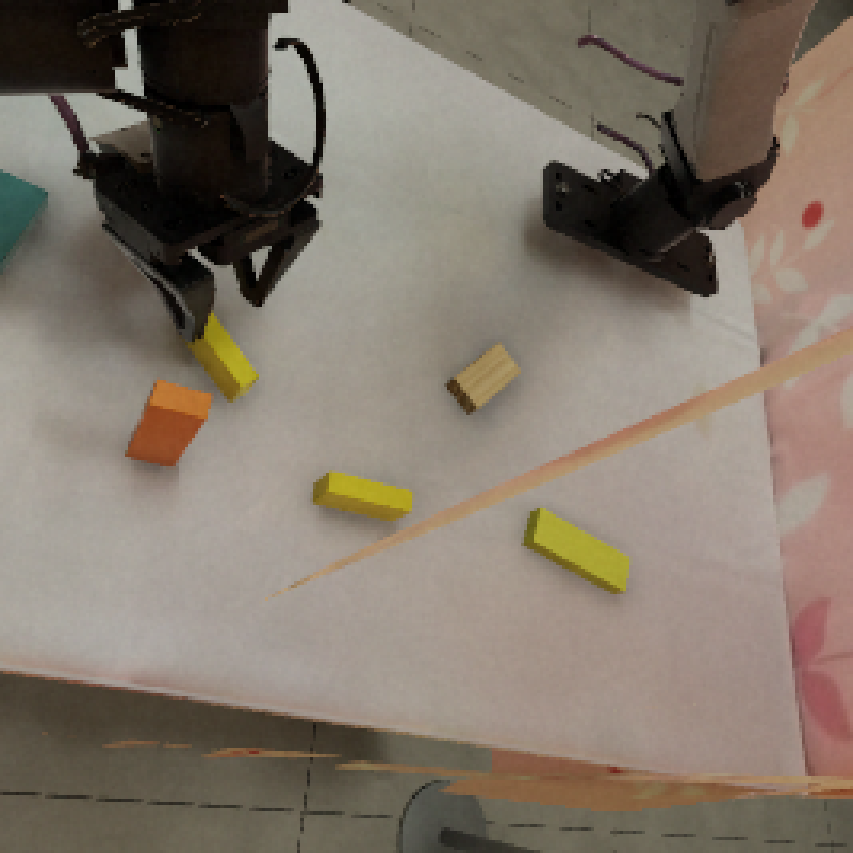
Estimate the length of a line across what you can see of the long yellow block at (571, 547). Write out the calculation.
Real size: about 9.0 cm
Edges: (527, 523), (626, 578)
Size in pixels = sqrt((626 - 527)^2 + (578 - 523)^2) = 113 px
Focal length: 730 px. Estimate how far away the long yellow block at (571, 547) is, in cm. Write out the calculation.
Depth = focal length * real size / size in pixels = 730 * 9.0 / 113 = 58.1 cm
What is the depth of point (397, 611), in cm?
47.3
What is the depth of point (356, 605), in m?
0.462
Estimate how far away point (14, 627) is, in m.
0.372
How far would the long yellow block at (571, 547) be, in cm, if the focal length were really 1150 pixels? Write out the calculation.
Depth = focal length * real size / size in pixels = 1150 * 9.0 / 113 = 91.6 cm
